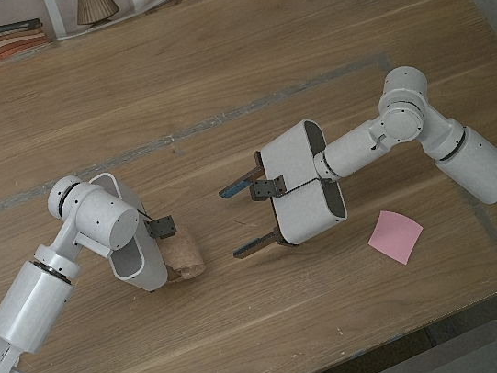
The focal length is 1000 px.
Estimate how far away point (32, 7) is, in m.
1.70
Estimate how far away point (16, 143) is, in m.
1.74
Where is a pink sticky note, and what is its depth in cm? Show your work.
Position in the image: (402, 230)
Opposite edges: (375, 226), (414, 244)
Span in pixels = √((414 - 375)² + (244 - 226)²) = 43 px
True span ≈ 7.0 cm
Depth = focal length · true span / span in pixels = 1000 · 7.0 / 43 = 162.8 cm
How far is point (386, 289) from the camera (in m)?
1.63
